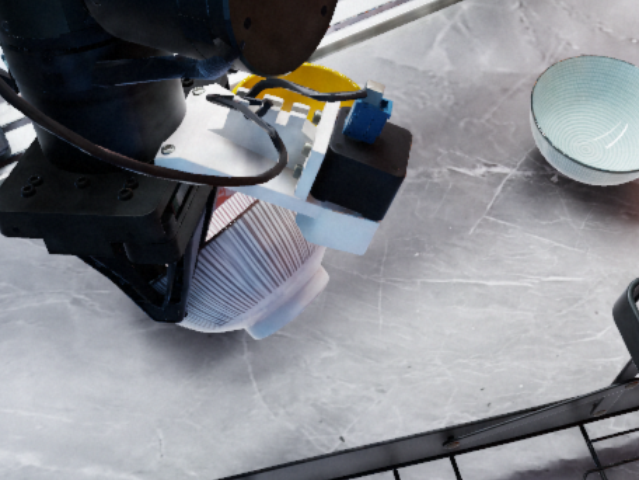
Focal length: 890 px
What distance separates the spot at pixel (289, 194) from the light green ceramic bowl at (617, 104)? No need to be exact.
Approximately 0.46 m.
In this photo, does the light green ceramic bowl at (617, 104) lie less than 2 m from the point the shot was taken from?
Yep.
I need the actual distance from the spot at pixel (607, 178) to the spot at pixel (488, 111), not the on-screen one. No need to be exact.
Approximately 0.13 m.
